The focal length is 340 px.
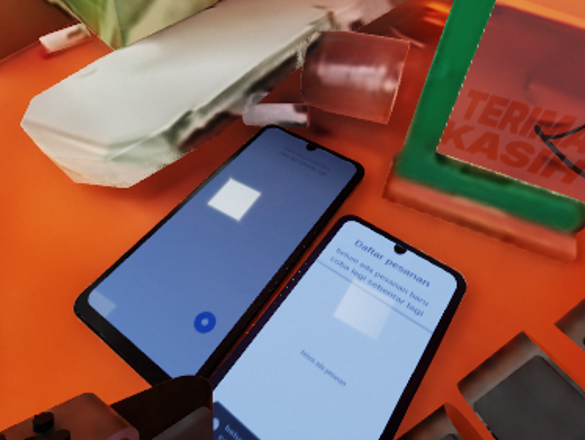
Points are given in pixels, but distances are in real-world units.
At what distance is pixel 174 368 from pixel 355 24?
30.0 cm

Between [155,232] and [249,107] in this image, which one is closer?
[155,232]

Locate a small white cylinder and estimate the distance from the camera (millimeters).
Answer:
(290,111), 241 millimeters

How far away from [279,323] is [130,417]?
0.09m

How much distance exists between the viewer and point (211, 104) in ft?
0.70

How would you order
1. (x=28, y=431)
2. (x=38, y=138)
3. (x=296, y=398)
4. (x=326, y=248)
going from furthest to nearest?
(x=38, y=138) → (x=326, y=248) → (x=296, y=398) → (x=28, y=431)

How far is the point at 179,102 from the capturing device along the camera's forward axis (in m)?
0.22

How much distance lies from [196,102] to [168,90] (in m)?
0.03

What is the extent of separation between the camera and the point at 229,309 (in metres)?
0.17

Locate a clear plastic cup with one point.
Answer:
(360, 66)

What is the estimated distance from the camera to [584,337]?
0.08 m

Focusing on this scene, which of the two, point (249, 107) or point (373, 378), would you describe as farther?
point (249, 107)

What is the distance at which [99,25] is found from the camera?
27.7 cm

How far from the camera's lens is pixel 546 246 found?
0.19 meters

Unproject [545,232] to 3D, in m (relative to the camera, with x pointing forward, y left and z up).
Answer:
(0.192, -0.139, -0.007)

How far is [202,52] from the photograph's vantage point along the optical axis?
0.852 feet

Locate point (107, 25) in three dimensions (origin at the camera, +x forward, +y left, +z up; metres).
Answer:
(0.274, 0.149, 0.154)

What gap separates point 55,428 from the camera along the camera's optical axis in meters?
0.07

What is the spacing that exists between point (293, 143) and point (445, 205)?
0.10m
